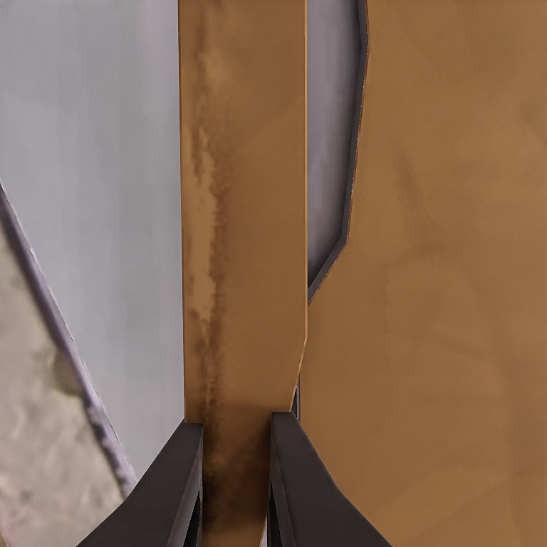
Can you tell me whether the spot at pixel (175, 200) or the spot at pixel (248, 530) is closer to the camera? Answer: The spot at pixel (248, 530)
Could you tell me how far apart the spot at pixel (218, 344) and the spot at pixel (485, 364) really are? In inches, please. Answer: 3.6 in
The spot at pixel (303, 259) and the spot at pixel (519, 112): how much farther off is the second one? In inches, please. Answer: 1.8 in
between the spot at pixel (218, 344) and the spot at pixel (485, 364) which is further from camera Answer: The spot at pixel (485, 364)
